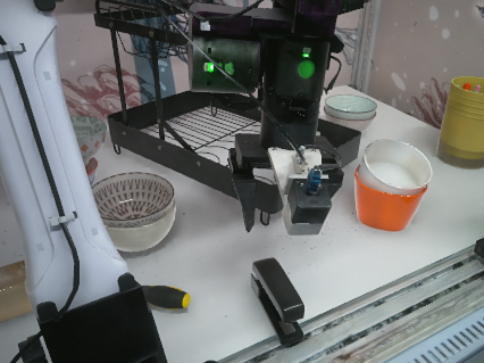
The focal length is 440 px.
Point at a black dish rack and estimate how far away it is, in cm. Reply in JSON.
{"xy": [189, 166], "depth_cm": 73.0}
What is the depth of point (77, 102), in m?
0.963
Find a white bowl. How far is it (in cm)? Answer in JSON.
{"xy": [410, 165], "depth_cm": 70.9}
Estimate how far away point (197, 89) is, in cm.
38.6
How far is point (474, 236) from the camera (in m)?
0.697
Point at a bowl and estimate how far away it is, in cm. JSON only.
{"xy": [136, 195], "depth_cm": 64.0}
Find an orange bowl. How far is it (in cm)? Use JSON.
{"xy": [368, 206], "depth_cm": 66.7}
